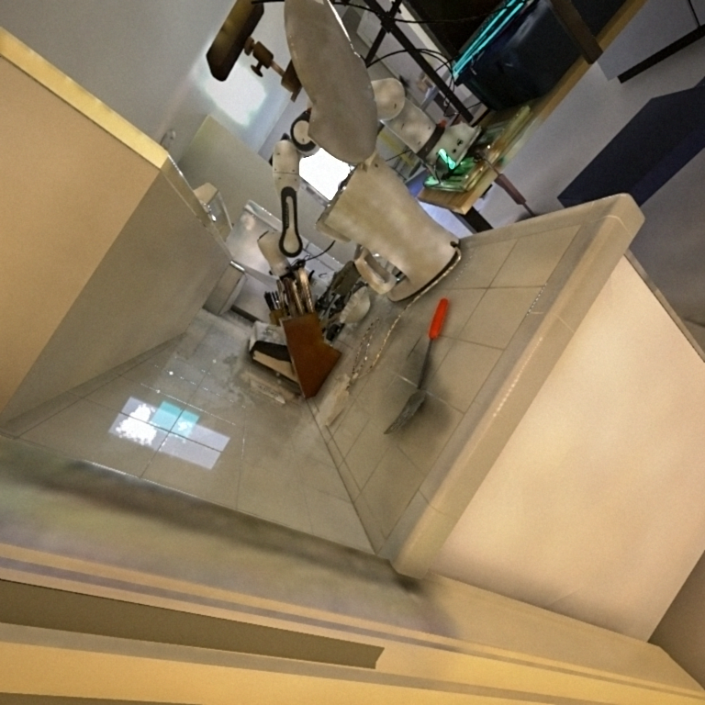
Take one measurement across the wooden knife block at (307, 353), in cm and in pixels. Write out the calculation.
Real size ≈ 13.9 cm
Edge pixels: (291, 359), (331, 346)
Size in pixels = √((331 − 291)² + (359 − 346)²) = 42 px
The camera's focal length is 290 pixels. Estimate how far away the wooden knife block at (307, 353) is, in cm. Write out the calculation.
Depth = focal length × real size ÷ size in pixels = 290 × 13.9 ÷ 42 = 96.0 cm
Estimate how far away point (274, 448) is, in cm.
56.3
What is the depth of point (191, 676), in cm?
23.1
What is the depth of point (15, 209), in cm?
24.3
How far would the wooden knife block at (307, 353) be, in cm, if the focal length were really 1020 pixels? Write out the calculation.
Depth = focal length × real size ÷ size in pixels = 1020 × 13.9 ÷ 42 = 337.6 cm
